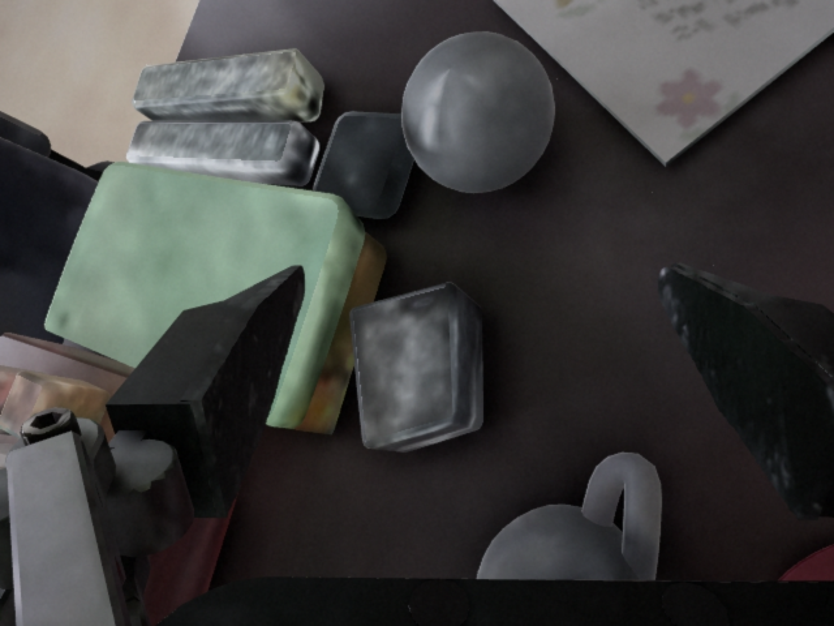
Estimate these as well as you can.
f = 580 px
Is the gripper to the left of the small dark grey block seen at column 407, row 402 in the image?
no

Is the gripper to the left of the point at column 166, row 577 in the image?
no

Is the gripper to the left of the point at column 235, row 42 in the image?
no

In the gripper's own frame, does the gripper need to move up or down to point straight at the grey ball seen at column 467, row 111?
up

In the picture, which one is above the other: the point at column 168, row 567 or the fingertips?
the fingertips

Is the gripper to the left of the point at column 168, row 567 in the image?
no

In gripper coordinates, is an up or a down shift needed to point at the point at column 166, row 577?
down

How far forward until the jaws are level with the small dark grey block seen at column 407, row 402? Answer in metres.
roughly 0.031 metres

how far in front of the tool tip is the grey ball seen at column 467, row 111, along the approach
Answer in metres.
roughly 0.072 metres

